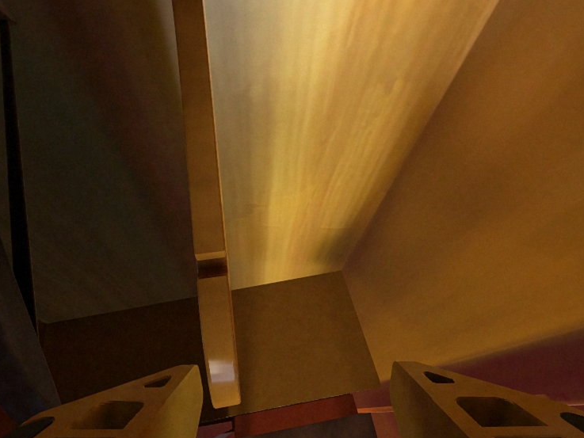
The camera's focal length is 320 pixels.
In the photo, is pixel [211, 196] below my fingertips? No.
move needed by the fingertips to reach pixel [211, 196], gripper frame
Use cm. About 3.6 centimetres to the left, 3.1 centimetres up and 7.9 centimetres forward.
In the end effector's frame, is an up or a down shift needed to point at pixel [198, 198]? For pointing at pixel [198, 198], the required vertical shift in the gripper's frame is up.
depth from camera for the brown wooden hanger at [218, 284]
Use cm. Approximately 14.8 centimetres.
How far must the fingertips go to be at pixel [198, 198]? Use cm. Looks like 9.4 centimetres.
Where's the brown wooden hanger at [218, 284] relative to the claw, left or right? It's left for the brown wooden hanger at [218, 284].
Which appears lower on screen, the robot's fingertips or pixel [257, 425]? Pixel [257, 425] is lower in the 2D image.
